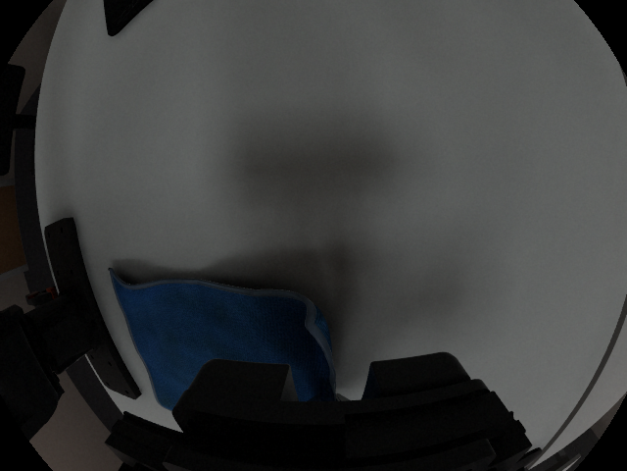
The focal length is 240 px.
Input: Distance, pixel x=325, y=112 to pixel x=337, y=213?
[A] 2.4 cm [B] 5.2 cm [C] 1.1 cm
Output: B
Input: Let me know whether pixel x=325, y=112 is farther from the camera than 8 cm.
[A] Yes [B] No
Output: A
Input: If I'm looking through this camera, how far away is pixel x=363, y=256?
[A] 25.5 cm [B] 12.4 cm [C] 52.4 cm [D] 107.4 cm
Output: B
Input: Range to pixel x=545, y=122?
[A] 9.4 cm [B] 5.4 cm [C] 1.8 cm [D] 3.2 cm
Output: A
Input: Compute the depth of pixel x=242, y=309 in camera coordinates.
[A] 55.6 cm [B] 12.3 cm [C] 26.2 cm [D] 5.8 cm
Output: B
